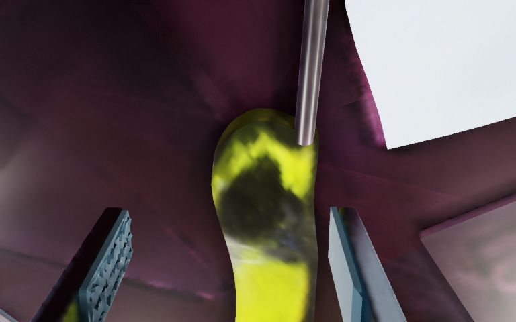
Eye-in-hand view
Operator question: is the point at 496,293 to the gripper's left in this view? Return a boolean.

False

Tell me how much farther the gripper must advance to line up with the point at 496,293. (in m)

0.061 m

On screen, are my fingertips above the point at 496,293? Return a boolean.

True

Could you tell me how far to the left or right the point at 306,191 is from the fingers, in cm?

Right: 2.9 cm

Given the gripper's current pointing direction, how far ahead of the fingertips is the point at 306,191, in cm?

3.1 cm

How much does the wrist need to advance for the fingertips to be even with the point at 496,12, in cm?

2.1 cm

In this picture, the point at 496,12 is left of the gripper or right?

Right

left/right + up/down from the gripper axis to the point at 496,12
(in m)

Right: 0.092 m / up: 0.075 m

